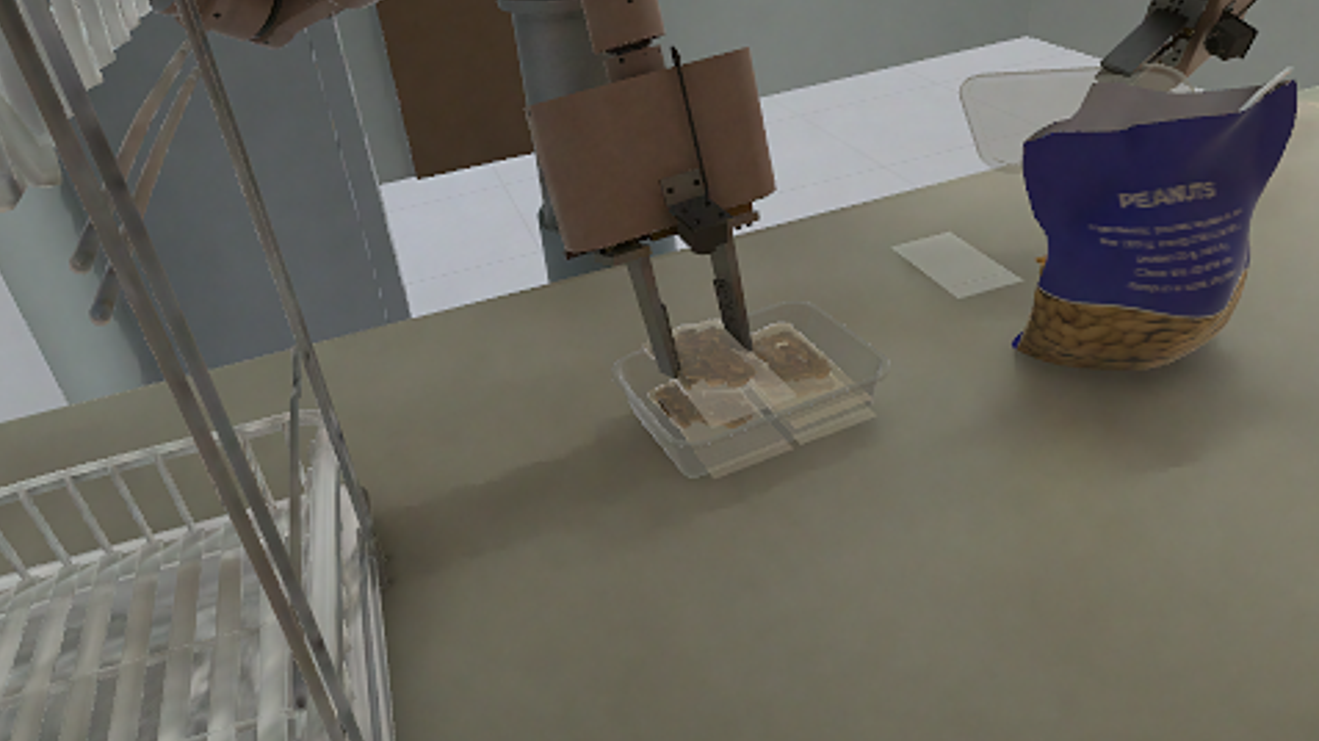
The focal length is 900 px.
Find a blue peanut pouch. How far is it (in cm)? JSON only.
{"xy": [1146, 167], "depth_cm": 55.0}
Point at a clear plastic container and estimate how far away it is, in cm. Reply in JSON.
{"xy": [847, 349], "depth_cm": 63.9}
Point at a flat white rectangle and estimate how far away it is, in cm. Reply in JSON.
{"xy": [966, 280], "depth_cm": 74.1}
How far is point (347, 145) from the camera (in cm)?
201.2
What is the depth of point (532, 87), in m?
1.05
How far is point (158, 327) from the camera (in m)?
0.22
